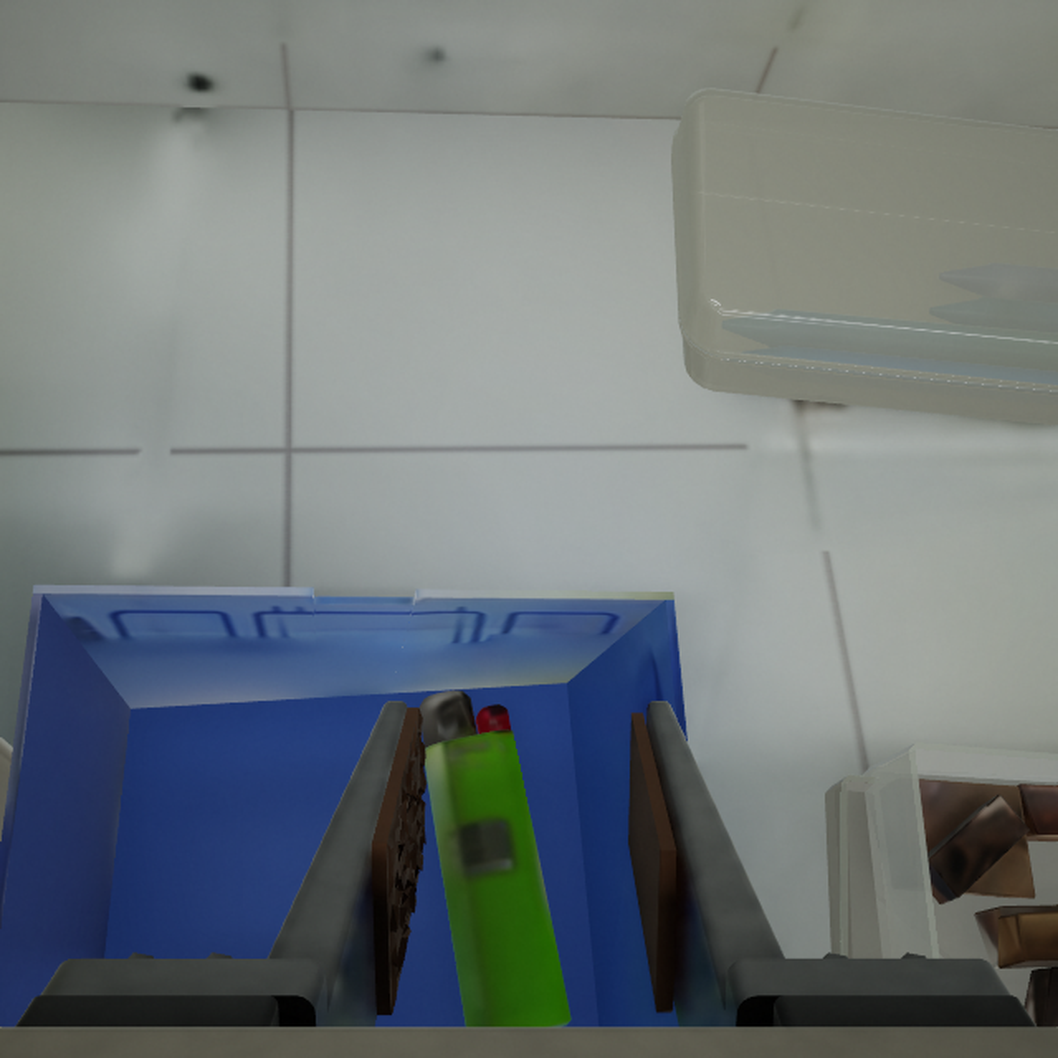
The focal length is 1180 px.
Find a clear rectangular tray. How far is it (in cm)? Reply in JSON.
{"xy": [857, 934], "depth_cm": 30.5}
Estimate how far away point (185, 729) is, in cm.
30.3
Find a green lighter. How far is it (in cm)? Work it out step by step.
Location: (488, 938)
Edge pixels: (441, 869), (538, 853)
Apparent size = √((538 - 441)² + (869 - 853)²) = 98 px
Actual size ≈ 2.4 cm
Distance from the camera = focal length × actual size / apparent size = 1180 × 2.4 / 98 = 28.9 cm
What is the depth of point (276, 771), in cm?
30.2
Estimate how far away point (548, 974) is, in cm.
27.8
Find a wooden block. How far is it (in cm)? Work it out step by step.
Location: (964, 858)
Edge pixels: (952, 830), (988, 869)
Apparent size = √((988 - 952)² + (869 - 830)²) = 53 px
Actual size ≈ 1.3 cm
Distance from the camera = focal length × actual size / apparent size = 1180 × 1.3 / 53 = 28.9 cm
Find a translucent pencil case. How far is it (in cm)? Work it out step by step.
Location: (961, 303)
Edge pixels: (852, 404), (881, 109)
Apparent size = √((881 - 852)² + (404 - 109)²) = 296 px
Actual size ≈ 9.1 cm
Distance from the camera = focal length × actual size / apparent size = 1180 × 9.1 / 296 = 36.3 cm
